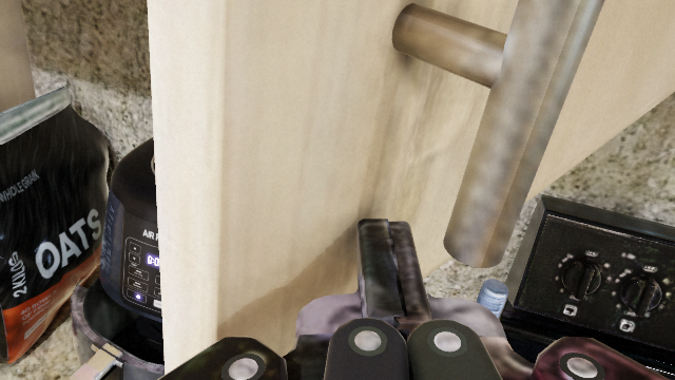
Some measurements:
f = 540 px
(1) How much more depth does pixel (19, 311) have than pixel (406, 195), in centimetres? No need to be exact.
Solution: 62 cm
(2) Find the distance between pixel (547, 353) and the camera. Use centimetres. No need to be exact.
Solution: 8 cm
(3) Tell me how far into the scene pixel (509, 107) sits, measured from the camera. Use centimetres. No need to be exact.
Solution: 9 cm
